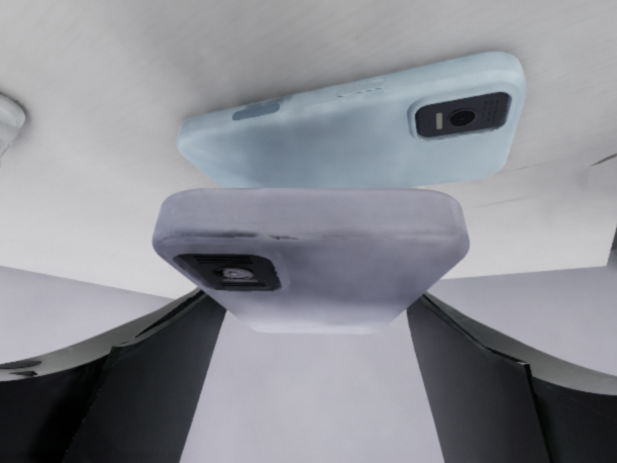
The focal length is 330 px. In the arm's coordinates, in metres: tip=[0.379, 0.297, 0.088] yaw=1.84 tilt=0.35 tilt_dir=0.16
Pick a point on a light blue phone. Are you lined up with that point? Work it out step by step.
Light blue phone: at (313, 133)
Where the gripper would land: (319, 155)
Offset right in the image ≈ -0.002 m
Offset up in the image ≈ 0.017 m
Image right, in the arm's axes = (cos(yaw), sin(yaw)) = (cos(1.84), sin(1.84)) = (-0.266, 0.964)
Image up, in the arm's axes = (-sin(yaw), cos(yaw)) = (-0.964, -0.266)
Move = offset right × image right + offset up × image up = -0.002 × (-0.266, 0.964) + 0.017 × (-0.964, -0.266) = (-0.016, -0.006) m
Goal = tip + move = (0.379, 0.297) + (-0.016, -0.006) = (0.363, 0.291) m
Length of the move = √((-0.016)² + (-0.006)²) = 0.017 m
Lined up (within 0.02 m)? 0.017 < 0.02, so yes
